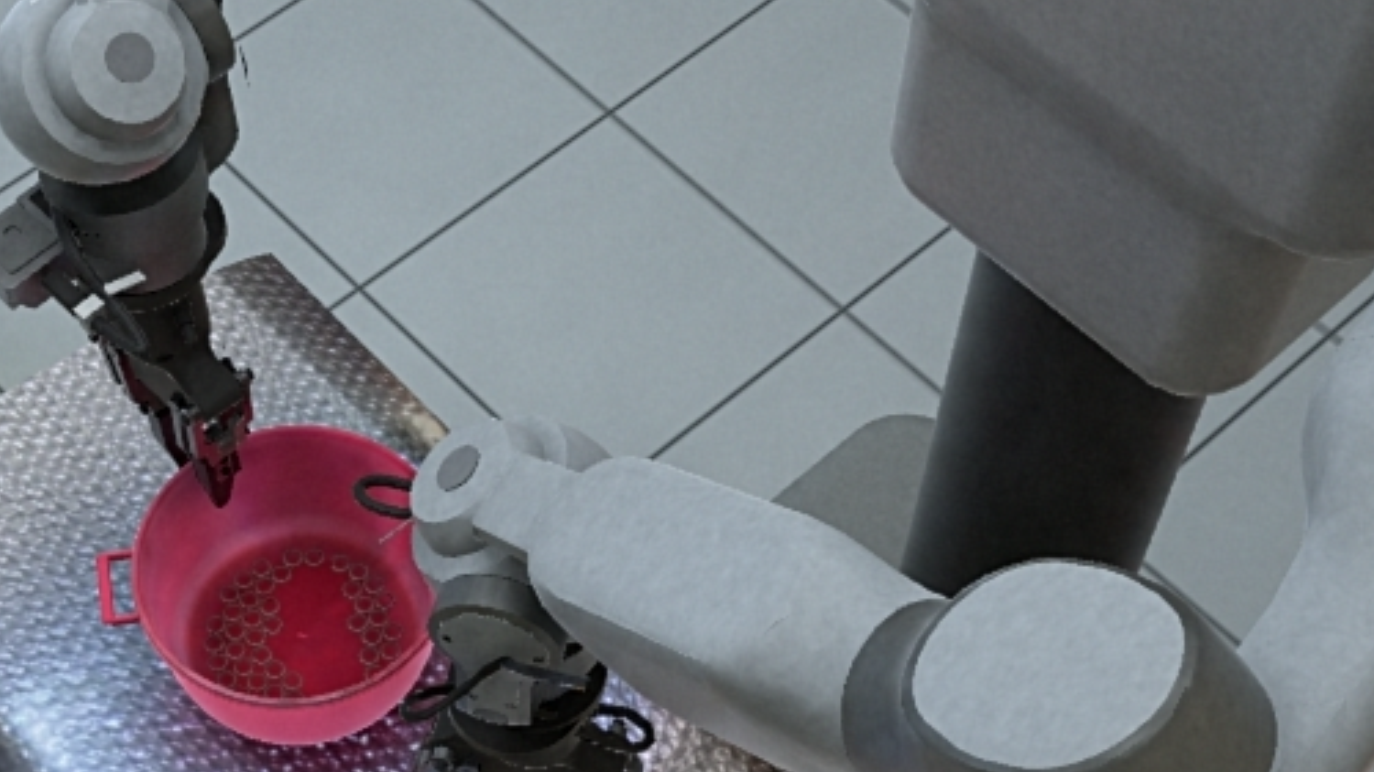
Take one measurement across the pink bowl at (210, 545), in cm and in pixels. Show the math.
Physical size ≈ 16.7 cm
Edges: (187, 691), (408, 461)
Size in the image = √((408 − 187)² + (691 − 461)²) = 319 px
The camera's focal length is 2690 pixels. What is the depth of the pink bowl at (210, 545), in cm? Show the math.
Depth = focal length × physical size ÷ size in the image = 2690 × 16.7 ÷ 319 = 140.8 cm
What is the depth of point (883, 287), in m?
2.492
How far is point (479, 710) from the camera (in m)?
1.151
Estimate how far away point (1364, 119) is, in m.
0.977
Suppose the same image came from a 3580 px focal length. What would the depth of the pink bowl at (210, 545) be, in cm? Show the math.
Depth = focal length × physical size ÷ size in the image = 3580 × 16.7 ÷ 319 = 187.4 cm
